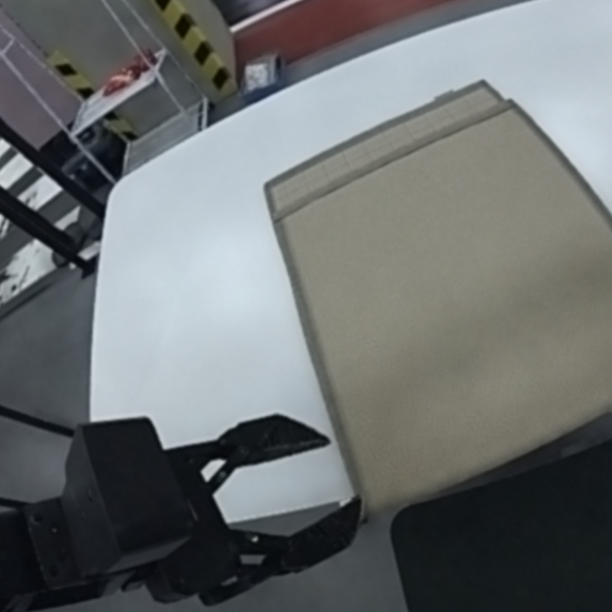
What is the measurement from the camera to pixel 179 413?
49.1cm

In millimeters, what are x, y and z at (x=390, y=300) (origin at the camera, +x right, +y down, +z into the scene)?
(82, -6, 432)

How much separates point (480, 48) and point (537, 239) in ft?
1.11

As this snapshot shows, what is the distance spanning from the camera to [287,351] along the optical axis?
0.46m

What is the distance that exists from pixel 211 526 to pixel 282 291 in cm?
30.5

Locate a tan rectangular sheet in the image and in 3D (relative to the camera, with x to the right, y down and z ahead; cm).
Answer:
(432, 387), at (11.1, 7.3, 38.0)

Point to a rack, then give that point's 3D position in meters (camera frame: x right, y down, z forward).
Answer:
[125, 29], at (-0.770, -1.112, 1.491)

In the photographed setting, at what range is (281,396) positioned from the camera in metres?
0.45

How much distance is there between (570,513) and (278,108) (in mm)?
841

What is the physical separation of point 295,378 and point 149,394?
0.20m

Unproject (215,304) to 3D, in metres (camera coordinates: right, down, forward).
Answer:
(-0.109, -0.002, 0.531)

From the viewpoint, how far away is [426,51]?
571 millimetres

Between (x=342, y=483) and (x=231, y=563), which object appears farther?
(x=342, y=483)

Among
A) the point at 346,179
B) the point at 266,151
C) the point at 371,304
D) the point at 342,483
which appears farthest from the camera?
the point at 266,151

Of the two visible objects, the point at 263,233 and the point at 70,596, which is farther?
the point at 263,233

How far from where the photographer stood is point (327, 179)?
0.53 metres

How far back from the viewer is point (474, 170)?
0.45 m

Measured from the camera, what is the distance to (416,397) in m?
0.38

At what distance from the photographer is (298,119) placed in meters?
0.61
